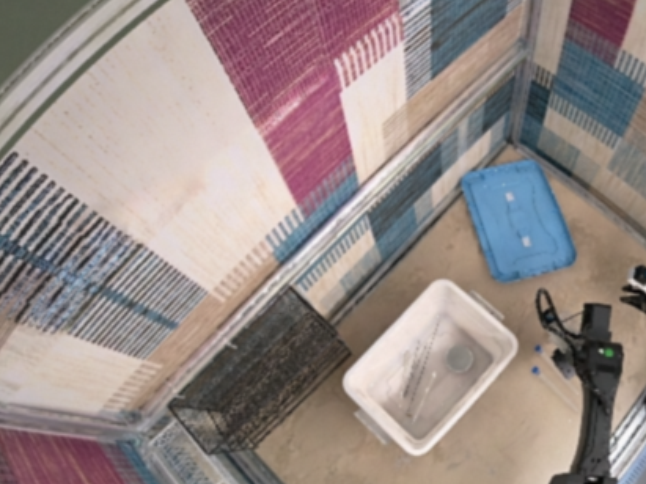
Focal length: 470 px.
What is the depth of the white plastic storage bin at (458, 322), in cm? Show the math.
Actual size ≈ 37.7 cm
Edge pixels: (369, 430), (490, 304)
Apparent size = sqrt((490 - 369)^2 + (430 - 304)^2) = 175 px
Distance = focal length * actual size / apparent size = 470 * 37.7 / 175 = 101.3 cm
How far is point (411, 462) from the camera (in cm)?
104.1
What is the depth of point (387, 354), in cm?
106.6
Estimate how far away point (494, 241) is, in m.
1.164
